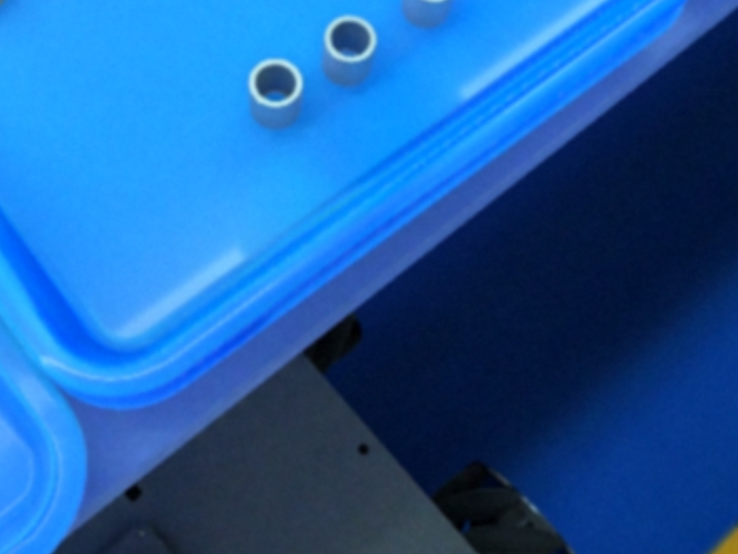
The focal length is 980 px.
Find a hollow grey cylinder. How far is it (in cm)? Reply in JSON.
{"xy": [284, 79], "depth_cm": 46.8}
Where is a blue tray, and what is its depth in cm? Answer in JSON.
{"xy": [39, 451], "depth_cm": 42.2}
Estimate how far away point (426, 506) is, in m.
0.84
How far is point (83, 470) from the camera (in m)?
0.40
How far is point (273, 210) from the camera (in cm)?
46.5
